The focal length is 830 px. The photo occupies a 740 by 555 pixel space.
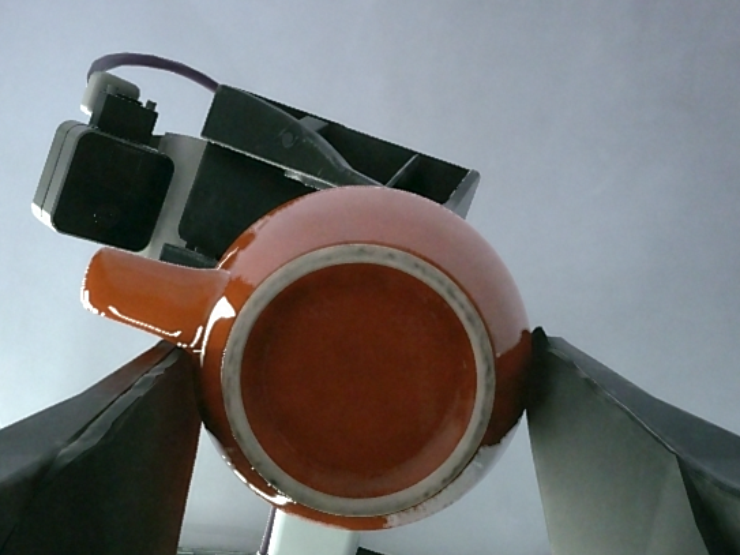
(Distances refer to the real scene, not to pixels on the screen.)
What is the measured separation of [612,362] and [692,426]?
2.382 ft

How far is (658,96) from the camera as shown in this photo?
0.70 metres

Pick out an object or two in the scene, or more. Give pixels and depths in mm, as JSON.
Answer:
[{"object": "small orange red cup", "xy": [372, 292], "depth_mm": 116}]

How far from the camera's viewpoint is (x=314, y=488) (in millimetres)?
114

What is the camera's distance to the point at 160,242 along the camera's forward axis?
0.33 metres

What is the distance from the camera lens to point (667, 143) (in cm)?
71.5

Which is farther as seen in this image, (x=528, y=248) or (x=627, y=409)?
(x=528, y=248)

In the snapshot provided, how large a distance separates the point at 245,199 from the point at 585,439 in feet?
0.70

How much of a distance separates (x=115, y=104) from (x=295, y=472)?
0.24 meters

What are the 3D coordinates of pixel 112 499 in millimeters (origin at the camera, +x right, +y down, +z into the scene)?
(-31, 27, 98)

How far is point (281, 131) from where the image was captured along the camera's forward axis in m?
0.28

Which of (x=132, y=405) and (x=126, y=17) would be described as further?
(x=126, y=17)

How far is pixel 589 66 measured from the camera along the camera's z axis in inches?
27.84

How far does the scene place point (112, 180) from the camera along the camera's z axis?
328 mm

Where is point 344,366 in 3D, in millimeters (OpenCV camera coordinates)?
(-4, 13, 117)

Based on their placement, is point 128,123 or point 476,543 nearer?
point 128,123

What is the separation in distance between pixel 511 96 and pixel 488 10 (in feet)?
0.25

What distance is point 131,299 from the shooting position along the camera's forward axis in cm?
13.8
